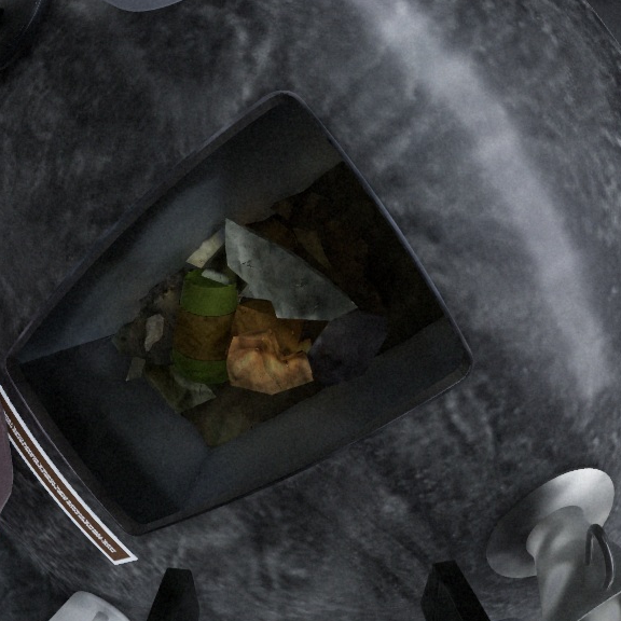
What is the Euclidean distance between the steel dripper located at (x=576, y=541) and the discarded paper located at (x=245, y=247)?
32.2 centimeters

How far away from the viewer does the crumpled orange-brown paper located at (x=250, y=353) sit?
34.3 centimeters

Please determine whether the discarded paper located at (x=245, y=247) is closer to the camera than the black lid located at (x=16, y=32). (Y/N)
N

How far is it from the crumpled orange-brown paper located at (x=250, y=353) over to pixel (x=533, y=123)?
29.7 centimeters

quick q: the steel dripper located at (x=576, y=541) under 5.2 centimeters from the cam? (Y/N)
N

